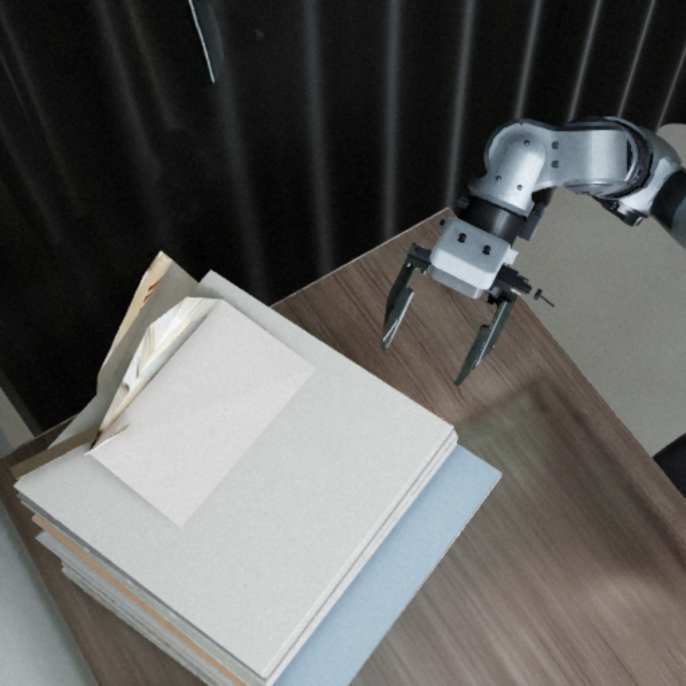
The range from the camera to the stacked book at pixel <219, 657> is 909 millimeters.
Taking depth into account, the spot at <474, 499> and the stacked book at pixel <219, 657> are 246 millimeters apart.
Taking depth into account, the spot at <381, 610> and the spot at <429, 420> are 158 millimeters apart.
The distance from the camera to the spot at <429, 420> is 942 millimeters.
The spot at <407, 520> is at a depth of 976 millimeters.
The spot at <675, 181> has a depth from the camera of 989 millimeters.
